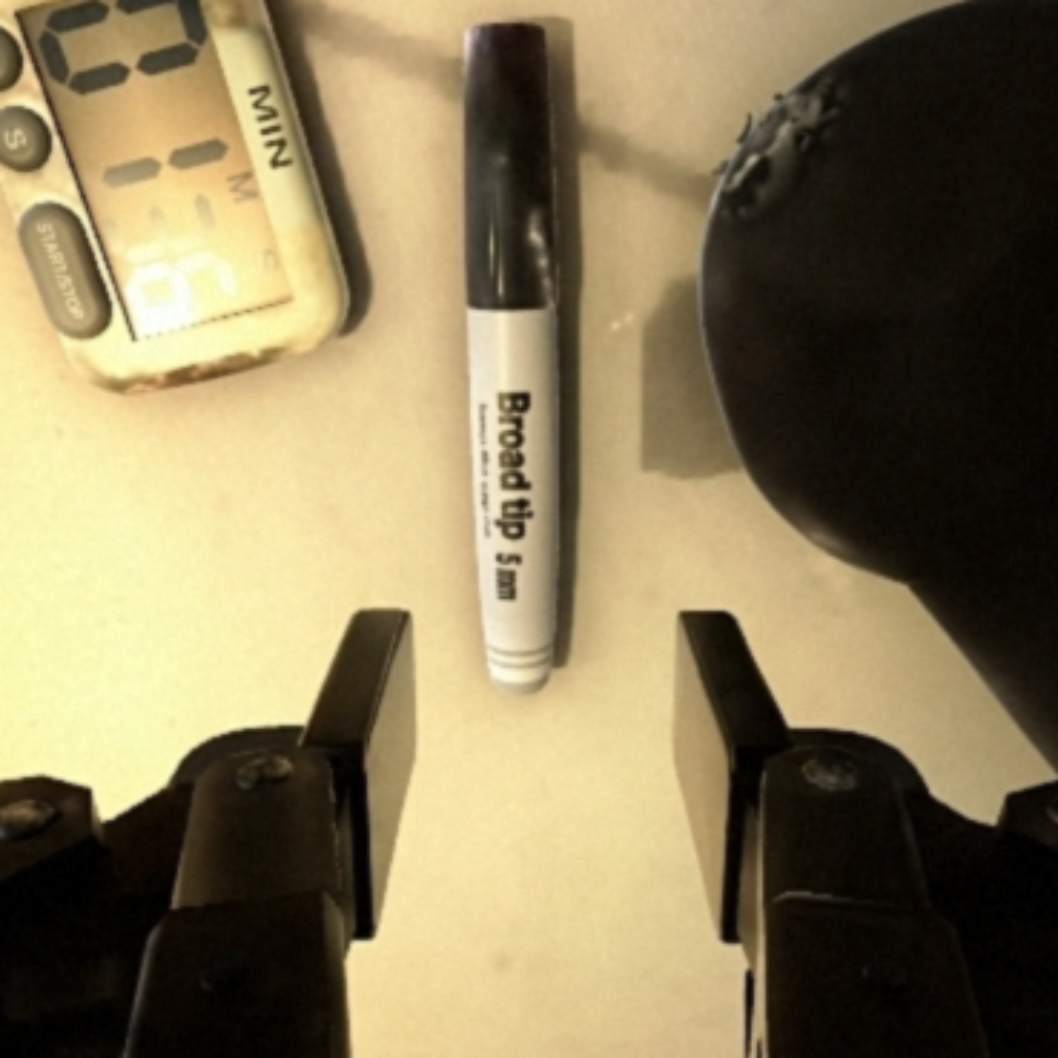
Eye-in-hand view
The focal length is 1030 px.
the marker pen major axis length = 14 centimeters.
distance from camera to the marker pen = 20 centimeters.
